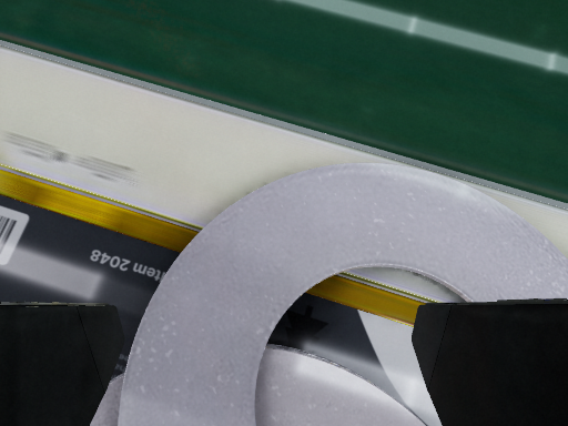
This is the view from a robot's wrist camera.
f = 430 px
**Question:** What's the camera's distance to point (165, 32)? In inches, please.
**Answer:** Roughly 8.9 inches.

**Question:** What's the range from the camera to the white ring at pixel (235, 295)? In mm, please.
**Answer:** Roughly 168 millimeters.

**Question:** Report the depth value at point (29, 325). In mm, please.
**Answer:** Roughly 66 millimeters.

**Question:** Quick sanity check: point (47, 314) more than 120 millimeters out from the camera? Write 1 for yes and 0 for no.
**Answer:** 0

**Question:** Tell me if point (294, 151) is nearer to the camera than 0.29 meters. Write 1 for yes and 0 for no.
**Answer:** 1

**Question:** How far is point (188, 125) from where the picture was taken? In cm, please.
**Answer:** Roughly 20.7 centimeters.

